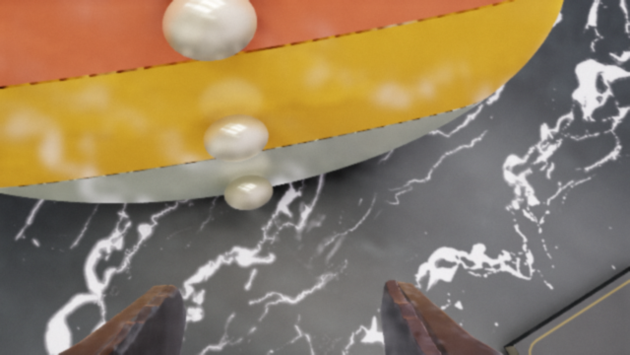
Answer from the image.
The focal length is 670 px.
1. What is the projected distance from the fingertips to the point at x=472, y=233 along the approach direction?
0.148 m.
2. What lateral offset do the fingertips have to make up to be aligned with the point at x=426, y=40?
Right: 0.043 m.
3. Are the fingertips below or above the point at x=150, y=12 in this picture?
Below.
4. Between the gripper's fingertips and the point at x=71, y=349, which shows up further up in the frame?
The gripper's fingertips.
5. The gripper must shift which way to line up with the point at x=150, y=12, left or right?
Left.
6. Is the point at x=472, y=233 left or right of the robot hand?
Right.
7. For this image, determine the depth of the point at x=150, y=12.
0.167 m.
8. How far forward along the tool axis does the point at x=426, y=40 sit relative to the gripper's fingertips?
0.095 m.
